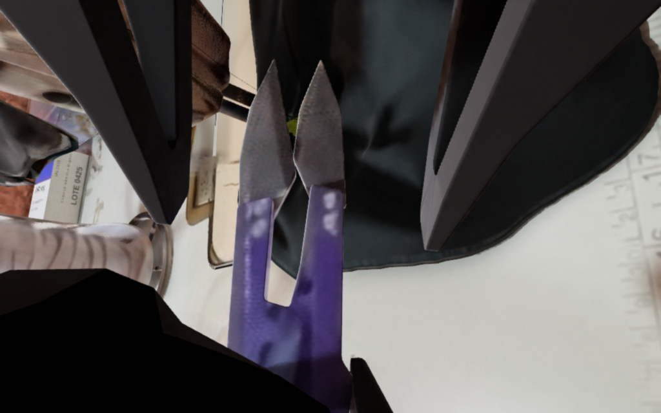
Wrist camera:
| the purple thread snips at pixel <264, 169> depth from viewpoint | 5.3 in. |
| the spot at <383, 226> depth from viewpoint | 9.0 in. |
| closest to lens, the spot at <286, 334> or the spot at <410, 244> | The spot at <286, 334>. |
